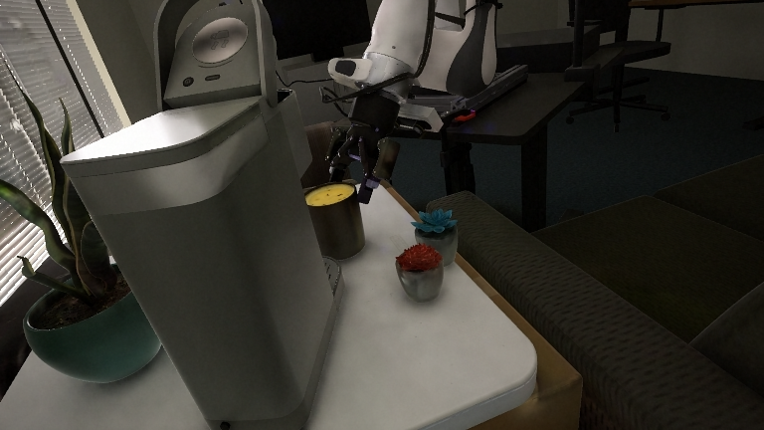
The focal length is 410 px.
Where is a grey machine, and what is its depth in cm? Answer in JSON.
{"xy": [202, 266], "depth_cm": 30.7}
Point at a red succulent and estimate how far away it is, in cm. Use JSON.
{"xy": [427, 274], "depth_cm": 50.7}
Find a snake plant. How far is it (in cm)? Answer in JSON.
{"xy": [73, 314], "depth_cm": 48.5}
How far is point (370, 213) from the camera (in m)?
0.789
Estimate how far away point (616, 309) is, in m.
0.540
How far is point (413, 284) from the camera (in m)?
0.516
